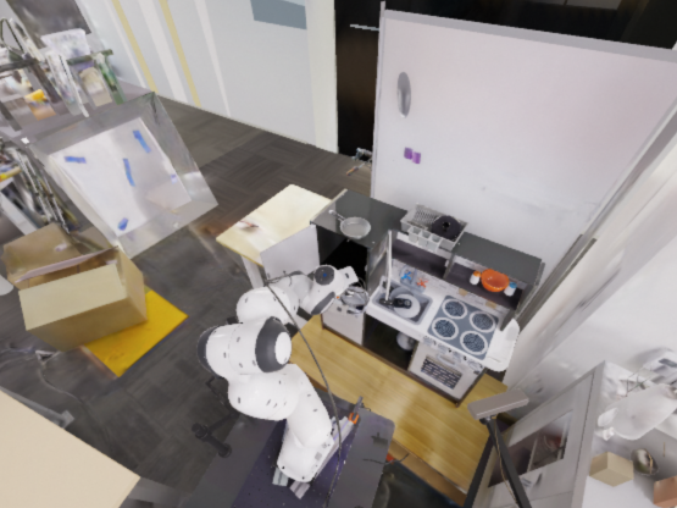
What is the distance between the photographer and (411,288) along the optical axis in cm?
155.7

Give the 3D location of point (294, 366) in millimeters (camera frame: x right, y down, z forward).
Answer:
(-136, 356, 961)

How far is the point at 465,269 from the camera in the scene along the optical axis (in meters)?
1.371

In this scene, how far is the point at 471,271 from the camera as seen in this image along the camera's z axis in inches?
53.55

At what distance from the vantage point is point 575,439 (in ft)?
3.208

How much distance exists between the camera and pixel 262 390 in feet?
2.243

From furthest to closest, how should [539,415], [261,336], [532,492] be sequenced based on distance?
[539,415] > [532,492] > [261,336]

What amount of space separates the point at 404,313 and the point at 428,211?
1.547ft

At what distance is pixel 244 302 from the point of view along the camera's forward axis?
0.741m

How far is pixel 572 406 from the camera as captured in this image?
3.636 feet

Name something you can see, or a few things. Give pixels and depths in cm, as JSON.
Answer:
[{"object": "cabinet door", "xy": [545, 465], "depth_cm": 106.8}, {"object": "brown box", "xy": [665, 492], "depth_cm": 76.1}, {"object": "big open carton", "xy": [82, 307], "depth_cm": 218.0}]

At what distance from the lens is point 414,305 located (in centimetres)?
146.2

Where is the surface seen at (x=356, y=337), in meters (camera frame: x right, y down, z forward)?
(0.107, 0.493, 1.793)

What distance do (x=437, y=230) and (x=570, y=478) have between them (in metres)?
0.904

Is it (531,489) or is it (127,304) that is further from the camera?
(127,304)

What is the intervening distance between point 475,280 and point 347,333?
0.838 meters

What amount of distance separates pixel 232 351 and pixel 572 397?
49.68 inches

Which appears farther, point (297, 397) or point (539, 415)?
point (539, 415)
